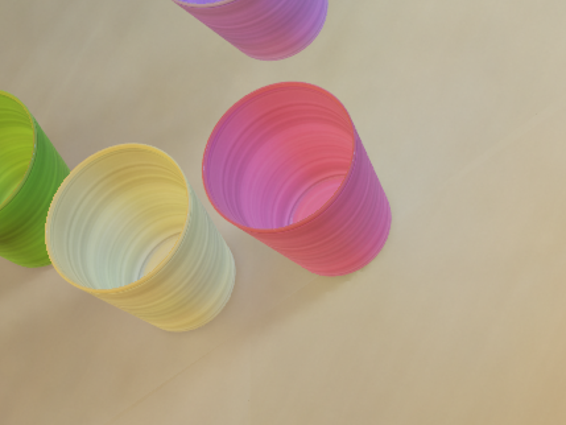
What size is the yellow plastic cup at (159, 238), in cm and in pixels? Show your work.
Physical size ~ 9.9 cm
Opposite edges: (58, 188), (234, 276)
Size in the image = sqrt((234 - 58)**2 + (276 - 188)**2) = 197 px
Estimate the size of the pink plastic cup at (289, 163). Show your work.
Physical size ~ 9.8 cm
Opposite edges: (219, 120), (390, 225)
Size in the image = sqrt((390 - 219)**2 + (225 - 120)**2) = 201 px
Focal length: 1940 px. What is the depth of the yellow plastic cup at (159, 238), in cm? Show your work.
Depth = focal length * physical size / size in the image = 1940 * 9.9 / 197 = 97.5 cm
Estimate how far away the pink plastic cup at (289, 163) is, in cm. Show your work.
Depth = focal length * physical size / size in the image = 1940 * 9.8 / 201 = 94.6 cm
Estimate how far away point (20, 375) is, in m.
1.00
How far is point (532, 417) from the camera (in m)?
0.87
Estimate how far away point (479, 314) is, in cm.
90.6
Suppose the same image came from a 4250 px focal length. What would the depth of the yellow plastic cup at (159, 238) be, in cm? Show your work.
Depth = focal length * physical size / size in the image = 4250 * 9.9 / 197 = 213.6 cm
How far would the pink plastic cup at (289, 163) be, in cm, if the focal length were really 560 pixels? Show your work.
Depth = focal length * physical size / size in the image = 560 * 9.8 / 201 = 27.3 cm
